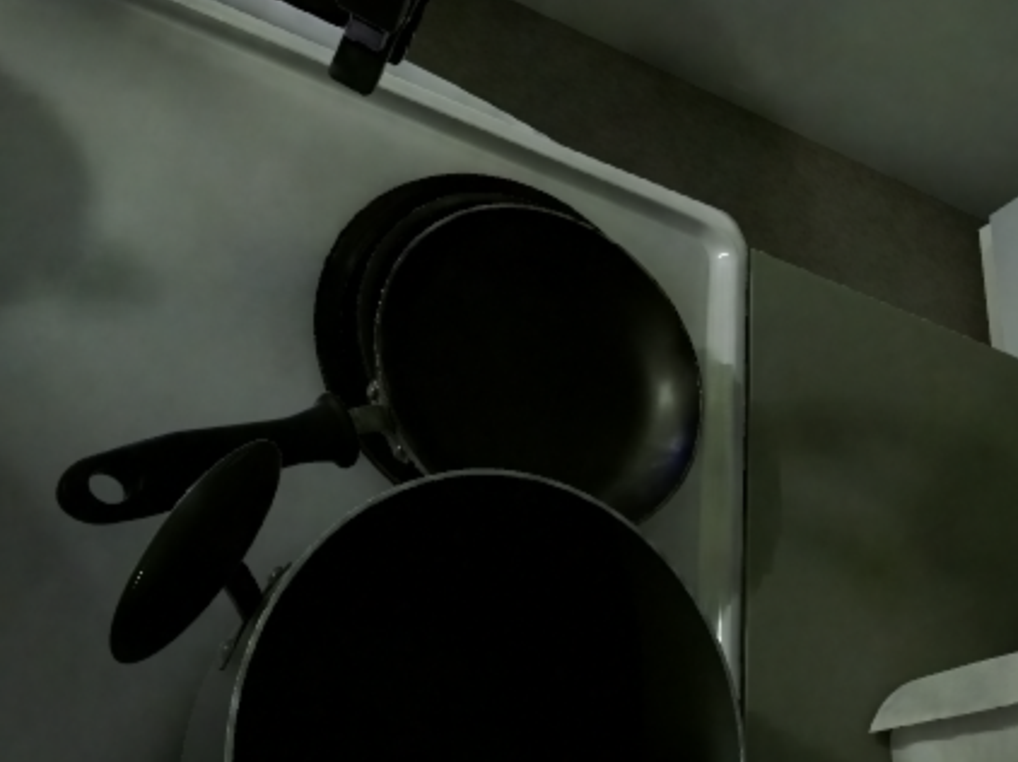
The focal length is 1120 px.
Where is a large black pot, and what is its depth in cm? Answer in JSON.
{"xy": [587, 702], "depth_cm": 58.3}
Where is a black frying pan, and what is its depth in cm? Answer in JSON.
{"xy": [498, 309], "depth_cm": 66.4}
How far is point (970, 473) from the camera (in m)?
0.821
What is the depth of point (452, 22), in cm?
203.6
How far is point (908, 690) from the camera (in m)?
0.677
